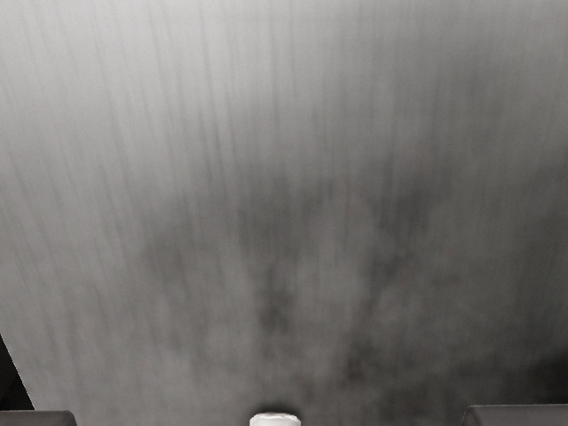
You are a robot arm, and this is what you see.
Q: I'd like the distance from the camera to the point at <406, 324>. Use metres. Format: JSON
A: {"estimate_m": 0.148}
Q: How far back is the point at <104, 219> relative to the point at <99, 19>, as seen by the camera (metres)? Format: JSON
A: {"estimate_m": 0.024}
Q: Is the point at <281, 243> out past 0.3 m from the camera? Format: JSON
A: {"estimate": false}
